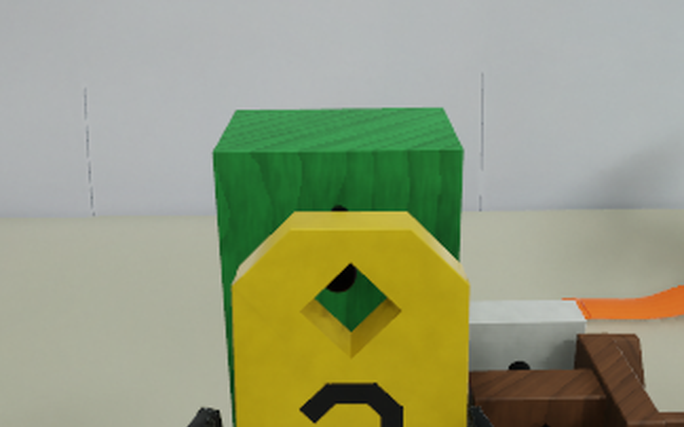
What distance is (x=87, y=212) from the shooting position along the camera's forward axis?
0.67 meters

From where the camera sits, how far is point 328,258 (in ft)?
0.32

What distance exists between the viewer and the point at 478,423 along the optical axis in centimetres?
10.7

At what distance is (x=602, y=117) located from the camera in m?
0.62

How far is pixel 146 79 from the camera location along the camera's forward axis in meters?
0.60

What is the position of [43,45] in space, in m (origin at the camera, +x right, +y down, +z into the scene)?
(-0.282, -0.162, 0.589)

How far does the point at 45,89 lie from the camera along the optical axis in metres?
0.61

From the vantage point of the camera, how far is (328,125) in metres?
0.14

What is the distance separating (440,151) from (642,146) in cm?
57.9

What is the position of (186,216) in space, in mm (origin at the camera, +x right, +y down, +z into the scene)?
(-156, -3, 655)

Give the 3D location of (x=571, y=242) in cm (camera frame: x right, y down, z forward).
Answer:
(20.9, 2.1, 59.6)

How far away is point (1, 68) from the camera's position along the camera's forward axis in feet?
1.97

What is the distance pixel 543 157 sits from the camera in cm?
63.6
